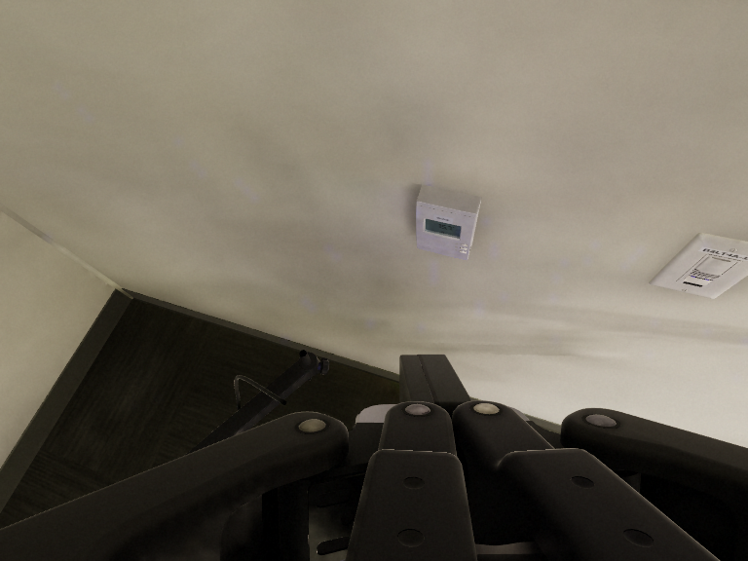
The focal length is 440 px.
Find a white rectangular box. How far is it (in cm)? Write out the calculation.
Position in the image: (441, 213)
Endpoints: (416, 216), (475, 228)
Apparent size = √((475 − 416)² + (228 − 216)²) = 60 px
Real size ≈ 7.5 cm
Depth = focal length × real size ÷ apparent size = 440 × 7.5 ÷ 60 = 55.0 cm
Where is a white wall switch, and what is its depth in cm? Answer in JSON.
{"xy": [696, 262], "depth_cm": 49.2}
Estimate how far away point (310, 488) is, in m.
0.067
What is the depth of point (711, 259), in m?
0.478
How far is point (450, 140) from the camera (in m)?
0.461
